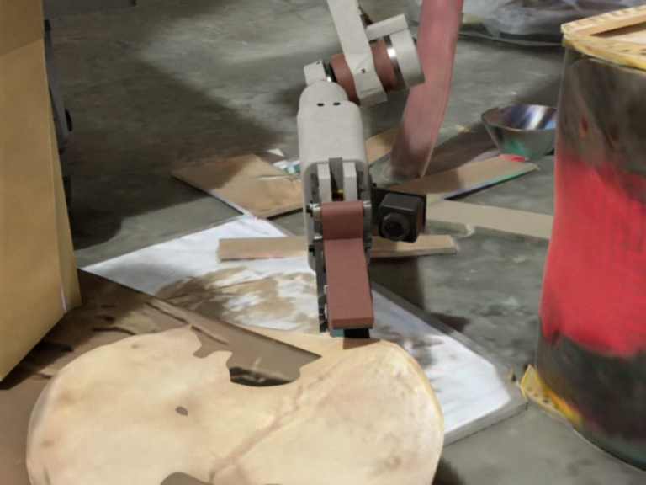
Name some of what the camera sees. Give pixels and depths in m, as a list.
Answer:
- cardboard strip (293, 247): 0.694 m

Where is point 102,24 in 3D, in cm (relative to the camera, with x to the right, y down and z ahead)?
(-43.3, -42.6, 161.6)

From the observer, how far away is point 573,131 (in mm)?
426

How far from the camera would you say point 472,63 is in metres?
1.241

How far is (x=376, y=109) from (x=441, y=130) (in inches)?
4.48

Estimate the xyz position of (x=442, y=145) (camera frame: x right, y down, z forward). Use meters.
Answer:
(0.136, -0.110, 0.932)

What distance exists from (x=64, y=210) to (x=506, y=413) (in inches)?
11.16

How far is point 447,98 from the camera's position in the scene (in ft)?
2.614

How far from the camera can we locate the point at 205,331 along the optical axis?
0.436 metres

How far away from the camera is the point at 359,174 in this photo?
48.2 cm

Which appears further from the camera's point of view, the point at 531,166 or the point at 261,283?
the point at 531,166

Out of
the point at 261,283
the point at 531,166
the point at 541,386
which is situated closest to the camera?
the point at 541,386

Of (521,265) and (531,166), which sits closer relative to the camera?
(521,265)

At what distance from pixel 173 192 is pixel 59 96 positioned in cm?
17.2

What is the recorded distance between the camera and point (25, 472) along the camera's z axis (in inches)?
13.66

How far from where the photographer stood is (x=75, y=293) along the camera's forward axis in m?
0.460

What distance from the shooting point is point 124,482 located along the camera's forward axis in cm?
33.5

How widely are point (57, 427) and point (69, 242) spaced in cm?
12.5
